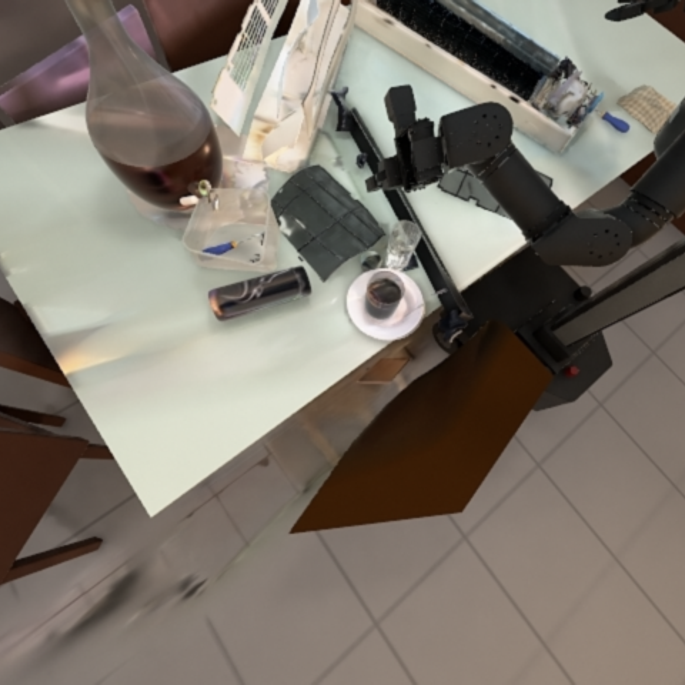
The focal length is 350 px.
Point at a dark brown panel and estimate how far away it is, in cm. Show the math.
Pixel: (434, 438)
Edges: (364, 525), (524, 345)
Span in the image = sqrt((524 - 364)^2 + (525 - 345)^2) = 241 px
True span: about 74.3 cm
Distance from the camera = focal length * true span / span in the image = 350 * 74.3 / 241 = 107.9 cm
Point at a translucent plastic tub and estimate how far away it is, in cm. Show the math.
Pixel: (244, 206)
Edges: (228, 269), (234, 188)
Span in the image = sqrt((234 - 228)^2 + (269 - 188)^2) = 81 px
True span: about 19.0 cm
Distance from the camera = focal length * true span / span in the image = 350 * 19.0 / 81 = 82.1 cm
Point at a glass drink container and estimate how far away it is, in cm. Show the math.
Pixel: (150, 110)
Edges: (95, 147), (174, 75)
Span in the image = sqrt((174 - 95)^2 + (147 - 75)^2) = 107 px
True span: about 20.9 cm
Distance from the camera = focal length * true span / span in the image = 350 * 20.9 / 107 = 68.4 cm
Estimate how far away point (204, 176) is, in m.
0.775
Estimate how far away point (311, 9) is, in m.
1.085
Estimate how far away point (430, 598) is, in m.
1.311
